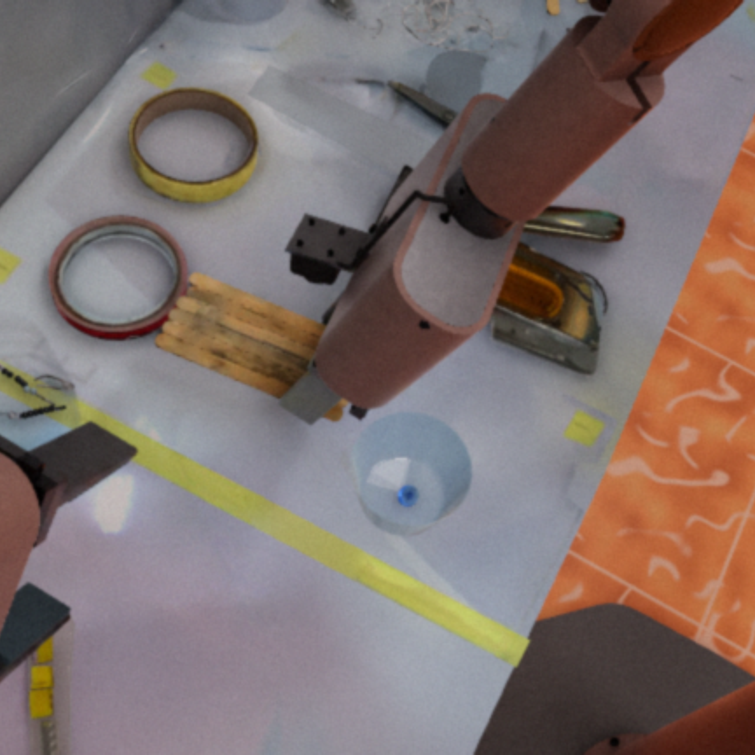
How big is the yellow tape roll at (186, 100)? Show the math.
Actual size ≈ 8.4 cm
Edges: (129, 145), (258, 145)
Size in the image = 258 − 129 = 129 px
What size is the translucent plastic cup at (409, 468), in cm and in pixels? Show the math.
Actual size ≈ 7.2 cm
Edges: (383, 416), (436, 523)
Size in the image = √((436 − 383)² + (523 − 416)²) = 119 px
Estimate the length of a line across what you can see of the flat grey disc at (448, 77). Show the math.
Actual size ≈ 3.8 cm
Edges: (426, 72), (477, 85)
Size in the image = √((477 − 426)² + (85 − 72)²) = 53 px
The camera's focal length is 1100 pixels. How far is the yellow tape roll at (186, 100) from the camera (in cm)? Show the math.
Distance = focal length × actual size / size in the image = 1100 × 8.4 / 129 = 71.6 cm
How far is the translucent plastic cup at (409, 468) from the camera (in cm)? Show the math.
Distance = focal length × actual size / size in the image = 1100 × 7.2 / 119 = 66.6 cm
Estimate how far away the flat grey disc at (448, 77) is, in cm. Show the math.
Distance = focal length × actual size / size in the image = 1100 × 3.8 / 53 = 78.9 cm
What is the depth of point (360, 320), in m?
0.475
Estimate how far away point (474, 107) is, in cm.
52.1
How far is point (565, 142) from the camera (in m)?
0.425
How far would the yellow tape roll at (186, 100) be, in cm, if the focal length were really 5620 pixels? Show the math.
Distance = focal length × actual size / size in the image = 5620 × 8.4 / 129 = 366.0 cm
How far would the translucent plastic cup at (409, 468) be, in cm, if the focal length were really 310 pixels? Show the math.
Distance = focal length × actual size / size in the image = 310 × 7.2 / 119 = 18.8 cm
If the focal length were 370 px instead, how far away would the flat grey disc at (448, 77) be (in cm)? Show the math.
Distance = focal length × actual size / size in the image = 370 × 3.8 / 53 = 26.5 cm
